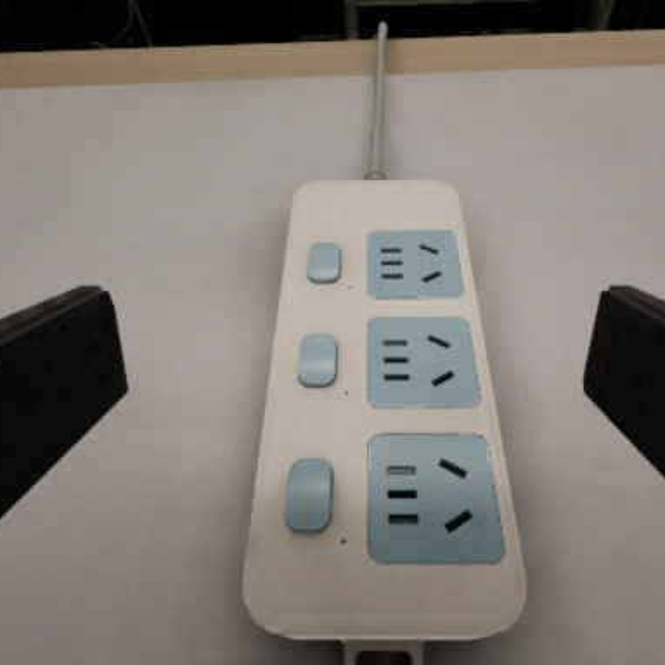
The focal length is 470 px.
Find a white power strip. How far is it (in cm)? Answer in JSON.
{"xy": [354, 510], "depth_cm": 12.1}
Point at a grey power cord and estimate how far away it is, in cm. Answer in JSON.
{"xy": [378, 70], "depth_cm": 29.3}
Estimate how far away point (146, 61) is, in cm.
35.7
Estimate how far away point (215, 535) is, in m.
0.14
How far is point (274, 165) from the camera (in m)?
0.25
